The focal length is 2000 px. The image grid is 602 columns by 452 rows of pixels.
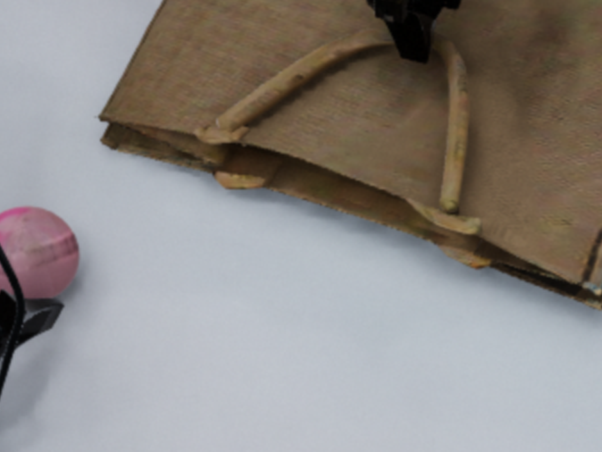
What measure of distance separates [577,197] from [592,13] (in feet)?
0.548

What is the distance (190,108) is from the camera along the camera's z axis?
1419 millimetres

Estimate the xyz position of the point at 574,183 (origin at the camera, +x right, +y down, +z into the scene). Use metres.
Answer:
(0.190, -0.030, 1.386)

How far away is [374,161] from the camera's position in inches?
54.09

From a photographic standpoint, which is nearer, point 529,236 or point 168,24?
point 529,236

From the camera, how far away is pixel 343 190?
4.634 ft

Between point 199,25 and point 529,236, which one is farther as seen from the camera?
point 199,25

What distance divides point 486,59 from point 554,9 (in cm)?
7.1

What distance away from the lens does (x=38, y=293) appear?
4.398 ft

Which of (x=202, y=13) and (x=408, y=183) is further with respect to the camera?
(x=202, y=13)

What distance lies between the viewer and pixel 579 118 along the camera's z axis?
1.416 meters

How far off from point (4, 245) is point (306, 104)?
0.237 metres

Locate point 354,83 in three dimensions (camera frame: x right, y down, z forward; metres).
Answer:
(0.038, -0.102, 1.434)

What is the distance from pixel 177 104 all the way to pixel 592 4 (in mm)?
317

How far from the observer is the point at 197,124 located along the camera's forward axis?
4.611 ft

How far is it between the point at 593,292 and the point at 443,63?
218 mm

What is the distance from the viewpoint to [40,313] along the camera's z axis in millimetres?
1299

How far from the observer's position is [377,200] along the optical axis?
1.407 metres

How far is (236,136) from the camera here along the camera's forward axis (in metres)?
1.384

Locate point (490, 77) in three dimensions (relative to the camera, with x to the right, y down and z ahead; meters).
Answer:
(0.136, -0.107, 1.440)

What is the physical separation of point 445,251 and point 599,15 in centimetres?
22.9
